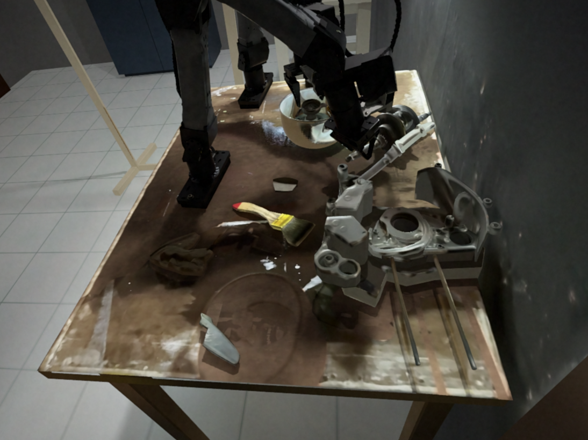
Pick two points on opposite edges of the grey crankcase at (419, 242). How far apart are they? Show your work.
Physical size ≈ 25.9 cm
Opposite edges: (324, 226), (484, 253)
Size in pixels = √((484 − 324)² + (253 − 226)²) = 162 px
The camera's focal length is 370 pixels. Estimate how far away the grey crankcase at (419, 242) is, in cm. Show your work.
Depth = focal length × physical size / size in pixels = 370 × 25.9 / 162 = 59.2 cm
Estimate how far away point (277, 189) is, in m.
0.856
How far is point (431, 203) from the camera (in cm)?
71.4
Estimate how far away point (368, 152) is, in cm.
79.7
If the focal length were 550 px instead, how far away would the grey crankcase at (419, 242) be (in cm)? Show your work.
Depth = focal length × physical size / size in pixels = 550 × 25.9 / 162 = 87.9 cm
